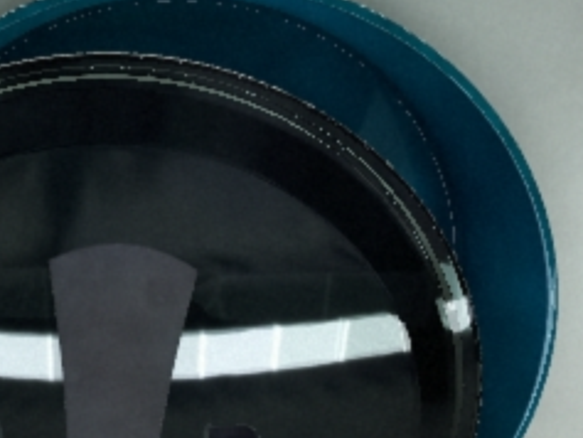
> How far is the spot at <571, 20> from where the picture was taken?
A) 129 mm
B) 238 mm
A)
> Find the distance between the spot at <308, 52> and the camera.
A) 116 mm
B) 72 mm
A)
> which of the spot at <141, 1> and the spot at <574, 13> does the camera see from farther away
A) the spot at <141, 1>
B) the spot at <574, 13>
B)
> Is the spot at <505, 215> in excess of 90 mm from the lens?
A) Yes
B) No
A)
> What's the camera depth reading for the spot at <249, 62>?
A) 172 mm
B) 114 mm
B)
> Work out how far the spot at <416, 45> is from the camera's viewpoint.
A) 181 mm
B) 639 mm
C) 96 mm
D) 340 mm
C)
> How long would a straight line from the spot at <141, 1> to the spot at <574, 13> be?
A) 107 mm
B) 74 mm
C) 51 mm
B)
